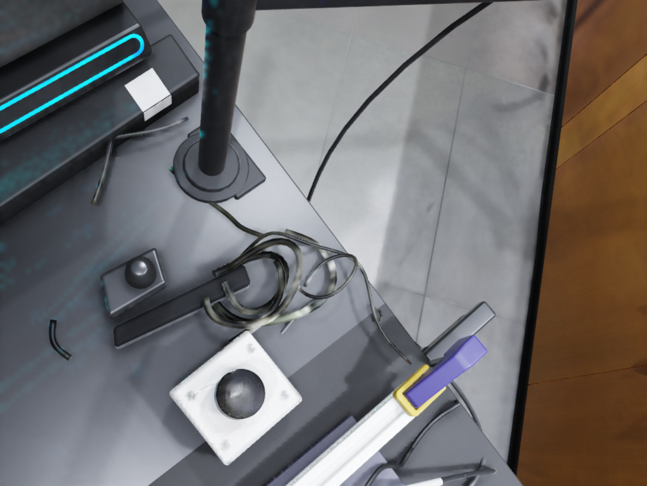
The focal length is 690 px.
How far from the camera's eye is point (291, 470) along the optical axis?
0.585 metres

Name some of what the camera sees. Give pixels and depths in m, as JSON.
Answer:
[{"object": "black bar", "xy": [166, 310], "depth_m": 0.597}, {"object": "small grey box", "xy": [134, 288], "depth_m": 0.598}]

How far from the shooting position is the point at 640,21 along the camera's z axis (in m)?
1.381

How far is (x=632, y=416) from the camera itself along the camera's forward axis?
1066 mm

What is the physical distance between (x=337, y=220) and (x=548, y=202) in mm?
518

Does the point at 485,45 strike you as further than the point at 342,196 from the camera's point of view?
Yes

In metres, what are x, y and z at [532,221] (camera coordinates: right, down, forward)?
(0.503, -0.051, 1.659)

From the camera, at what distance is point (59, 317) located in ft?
1.971

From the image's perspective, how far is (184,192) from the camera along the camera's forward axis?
646 millimetres

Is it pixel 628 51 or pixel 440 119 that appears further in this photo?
pixel 440 119

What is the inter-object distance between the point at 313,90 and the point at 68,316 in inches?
45.14

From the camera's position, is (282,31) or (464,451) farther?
(282,31)

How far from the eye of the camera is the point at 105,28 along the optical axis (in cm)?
59.1

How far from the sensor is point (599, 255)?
1299mm

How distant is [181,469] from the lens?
0.588 meters

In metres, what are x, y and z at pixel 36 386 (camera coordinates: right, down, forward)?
(-0.242, 0.121, 0.583)

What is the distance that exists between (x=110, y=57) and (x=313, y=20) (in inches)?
46.45

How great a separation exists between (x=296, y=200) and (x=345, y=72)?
107.5 cm
